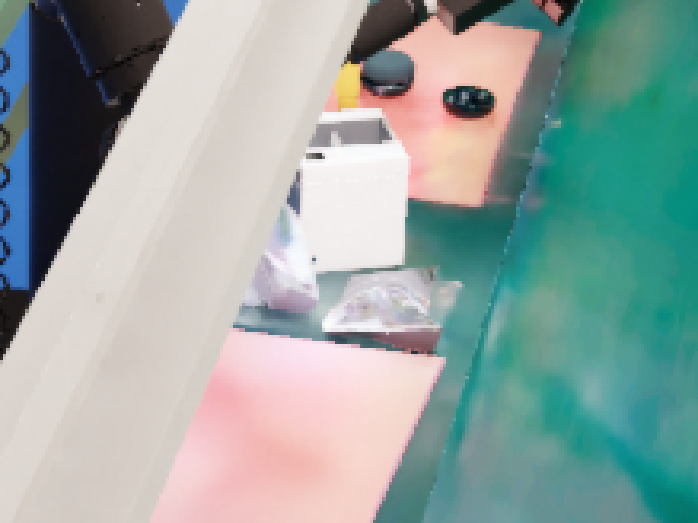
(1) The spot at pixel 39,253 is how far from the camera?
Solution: 485 cm
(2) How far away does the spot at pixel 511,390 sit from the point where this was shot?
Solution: 426 cm
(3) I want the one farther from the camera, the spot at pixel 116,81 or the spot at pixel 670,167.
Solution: the spot at pixel 670,167
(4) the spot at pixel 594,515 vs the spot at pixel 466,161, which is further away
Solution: the spot at pixel 466,161
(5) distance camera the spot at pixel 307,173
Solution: 440 cm
